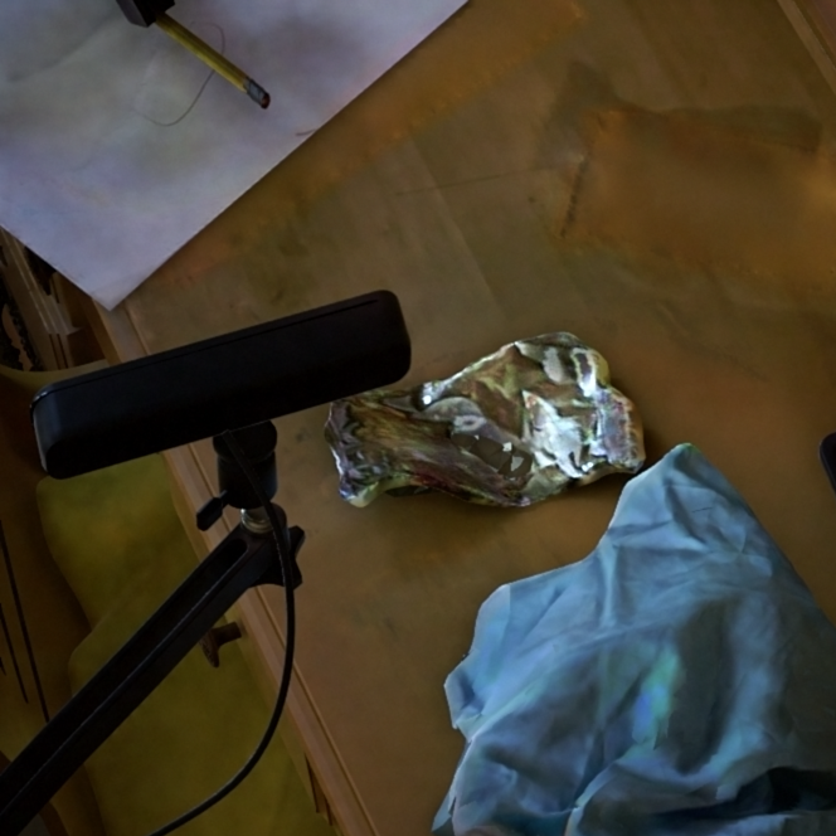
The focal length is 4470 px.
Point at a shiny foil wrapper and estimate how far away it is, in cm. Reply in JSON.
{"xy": [548, 392], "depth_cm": 232.2}
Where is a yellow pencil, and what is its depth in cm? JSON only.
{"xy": [194, 47], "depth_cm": 242.3}
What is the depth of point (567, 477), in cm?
230.2
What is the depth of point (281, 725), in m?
2.36
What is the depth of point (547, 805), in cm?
208.7
